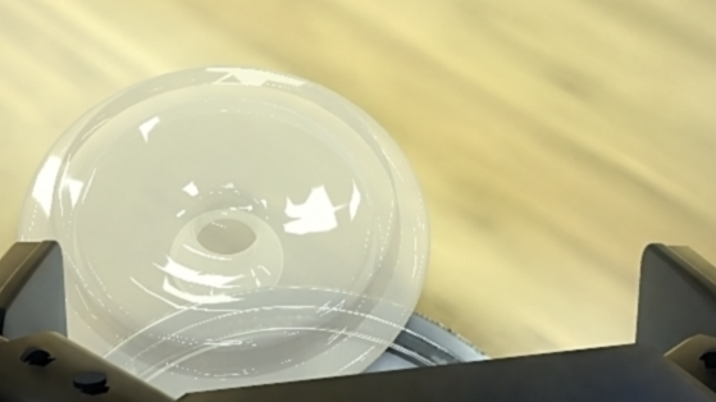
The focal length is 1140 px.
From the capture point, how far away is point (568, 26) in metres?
0.31

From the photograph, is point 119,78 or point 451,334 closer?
point 451,334

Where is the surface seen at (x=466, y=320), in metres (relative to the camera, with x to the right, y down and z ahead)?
(0.025, 0.027, 0.261)

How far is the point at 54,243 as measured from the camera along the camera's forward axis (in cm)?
16.2

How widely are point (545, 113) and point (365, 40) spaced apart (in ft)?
0.17

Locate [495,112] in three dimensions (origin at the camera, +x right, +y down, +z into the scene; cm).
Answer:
(3.5, -2.3, 29.2)

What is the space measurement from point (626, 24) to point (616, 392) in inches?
10.89

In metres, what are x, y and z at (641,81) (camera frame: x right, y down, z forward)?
(0.074, -0.031, 0.300)

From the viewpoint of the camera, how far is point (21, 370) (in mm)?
98

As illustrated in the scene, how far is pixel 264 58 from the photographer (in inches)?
11.74

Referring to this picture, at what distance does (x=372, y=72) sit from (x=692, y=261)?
150mm

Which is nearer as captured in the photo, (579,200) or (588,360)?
(588,360)

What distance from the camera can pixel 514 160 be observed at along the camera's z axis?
11.21 inches

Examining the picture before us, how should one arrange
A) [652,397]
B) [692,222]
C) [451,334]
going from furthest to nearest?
[692,222], [451,334], [652,397]

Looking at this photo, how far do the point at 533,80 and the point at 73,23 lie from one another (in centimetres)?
12.3

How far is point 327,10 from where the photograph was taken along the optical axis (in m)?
0.31

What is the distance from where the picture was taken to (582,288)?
0.875 ft

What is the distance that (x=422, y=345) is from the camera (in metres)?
0.25

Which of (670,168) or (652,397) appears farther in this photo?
(670,168)

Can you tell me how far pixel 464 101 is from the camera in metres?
0.29

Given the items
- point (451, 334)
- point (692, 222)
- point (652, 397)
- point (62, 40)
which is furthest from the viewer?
point (62, 40)

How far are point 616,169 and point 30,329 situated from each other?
6.95 inches
